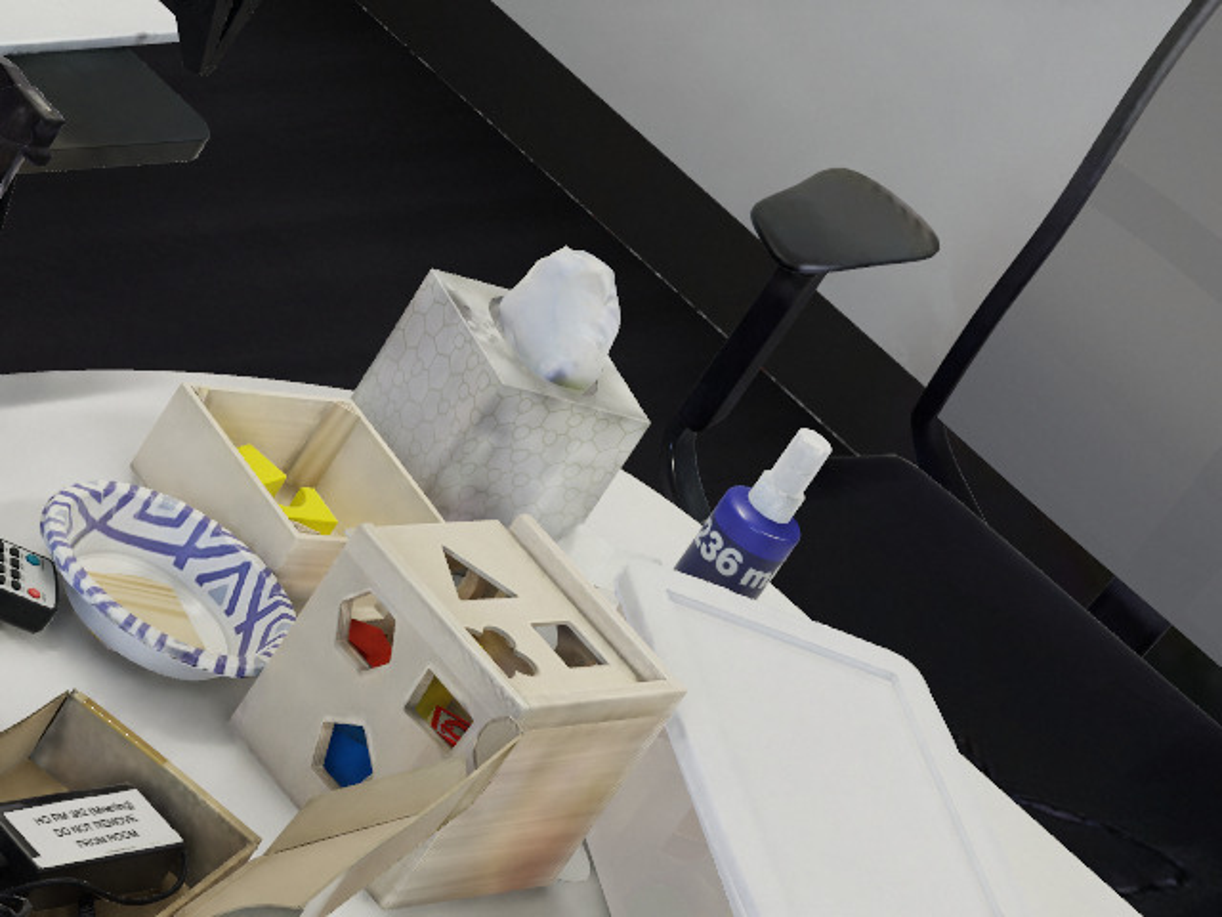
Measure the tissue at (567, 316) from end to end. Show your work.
Physical span ~ 7.5 cm
Endpoints: (524, 360), (612, 272)
Span in pixels = sqrt((612 - 524)**2 + (360 - 272)**2) = 124 px
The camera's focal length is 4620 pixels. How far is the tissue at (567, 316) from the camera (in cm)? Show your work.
Distance from the camera = focal length * physical span / span in pixels = 4620 * 7.5 / 124 = 279.4 cm
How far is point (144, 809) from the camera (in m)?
2.236
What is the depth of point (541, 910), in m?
2.432
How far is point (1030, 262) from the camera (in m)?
3.511
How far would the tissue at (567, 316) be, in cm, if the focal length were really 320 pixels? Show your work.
Distance from the camera = focal length * physical span / span in pixels = 320 * 7.5 / 124 = 19.4 cm
